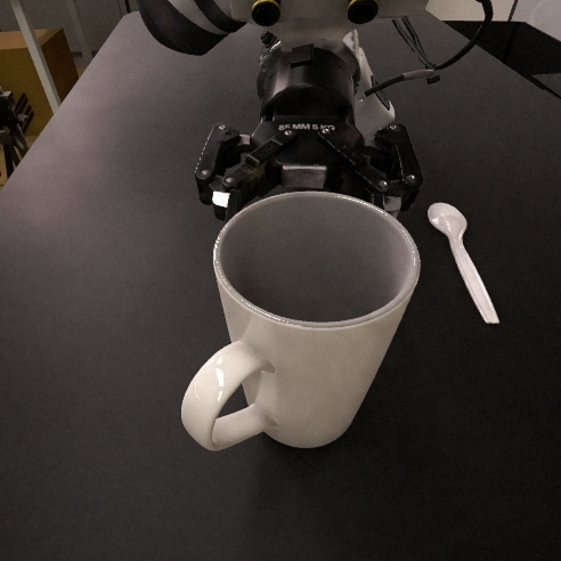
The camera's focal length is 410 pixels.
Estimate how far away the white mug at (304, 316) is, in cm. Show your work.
True span ≈ 13.9 cm
Opposite edges: (279, 442), (330, 192)
Apparent span = √((330 − 279)² + (442 − 192)²) = 255 px
Distance from the camera = focal length × true span / apparent span = 410 × 13.9 / 255 = 22.3 cm
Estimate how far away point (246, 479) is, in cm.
22.6
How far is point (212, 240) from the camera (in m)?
0.376
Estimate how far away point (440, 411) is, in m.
0.246
